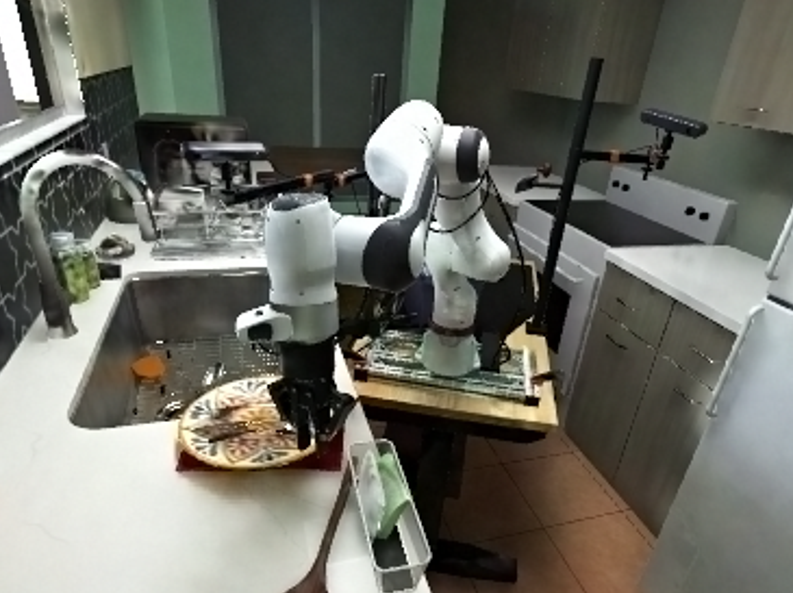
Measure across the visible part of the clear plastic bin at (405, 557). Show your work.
Actual size ~ 23.2 cm
Edge pixels: (374, 440), (409, 592)
Apparent size = sqrt((409 - 374)**2 + (592 - 440)**2) = 156 px
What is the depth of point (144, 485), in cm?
77.4
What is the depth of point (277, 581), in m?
0.65
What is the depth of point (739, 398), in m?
1.29
